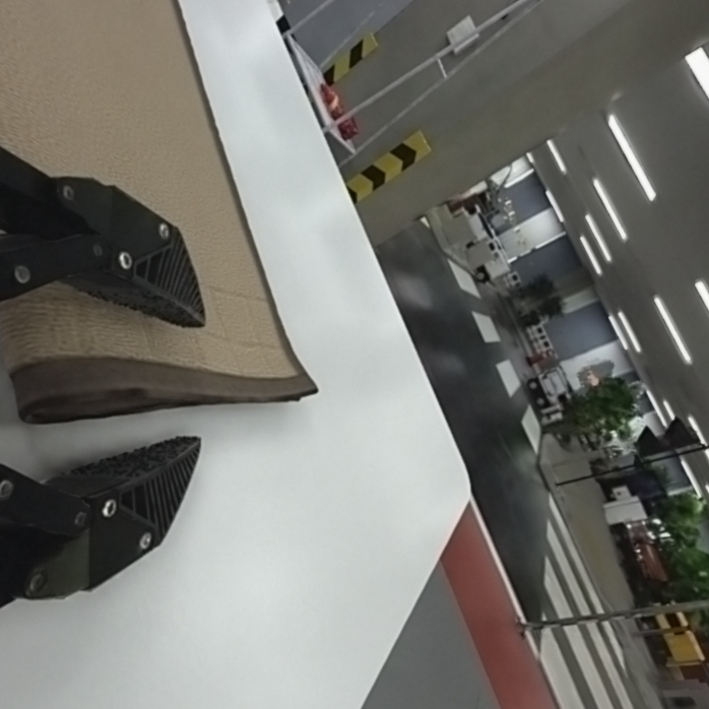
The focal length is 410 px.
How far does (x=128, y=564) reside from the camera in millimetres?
127

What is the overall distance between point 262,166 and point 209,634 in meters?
0.37

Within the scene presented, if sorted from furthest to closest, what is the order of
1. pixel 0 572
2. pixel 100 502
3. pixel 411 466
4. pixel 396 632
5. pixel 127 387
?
pixel 411 466
pixel 396 632
pixel 127 387
pixel 100 502
pixel 0 572

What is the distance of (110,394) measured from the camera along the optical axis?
148mm

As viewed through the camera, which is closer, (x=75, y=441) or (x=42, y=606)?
(x=42, y=606)

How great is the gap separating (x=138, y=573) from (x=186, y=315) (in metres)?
0.10

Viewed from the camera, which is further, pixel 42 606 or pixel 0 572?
pixel 42 606

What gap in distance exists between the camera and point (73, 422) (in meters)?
0.16

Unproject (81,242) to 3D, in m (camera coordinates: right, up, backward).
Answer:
(-0.069, 0.028, -0.105)

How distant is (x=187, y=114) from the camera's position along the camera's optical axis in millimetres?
298

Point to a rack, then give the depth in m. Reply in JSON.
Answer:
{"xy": [330, 127], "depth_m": 1.884}

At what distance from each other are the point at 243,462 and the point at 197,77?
0.31 meters

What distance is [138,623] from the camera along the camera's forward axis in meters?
0.15

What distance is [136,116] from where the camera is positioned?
25.1 centimetres

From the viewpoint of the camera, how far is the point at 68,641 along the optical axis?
0.13 m

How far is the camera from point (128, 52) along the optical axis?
0.890 feet

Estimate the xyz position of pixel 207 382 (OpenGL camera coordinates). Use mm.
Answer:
(-71, -14, -199)

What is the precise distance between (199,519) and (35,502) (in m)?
0.10
